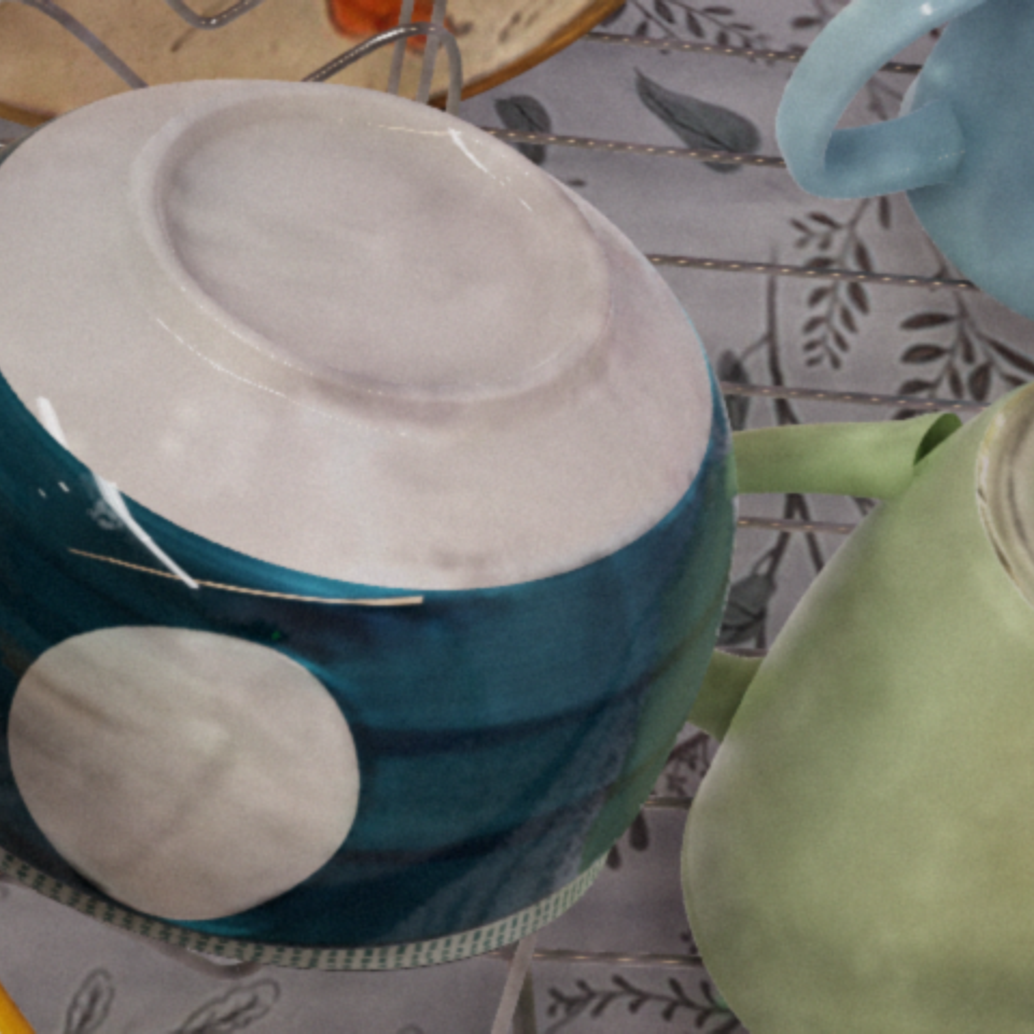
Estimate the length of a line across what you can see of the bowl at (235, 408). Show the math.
Physical size ≈ 10.5 cm
Edge pixels: (144, 919), (417, 101)
Size in the image = sqrt((417 - 144)^2 + (919 - 101)^2) = 862 px
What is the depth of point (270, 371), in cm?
28.9
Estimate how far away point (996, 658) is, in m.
0.343
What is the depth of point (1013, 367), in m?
0.549
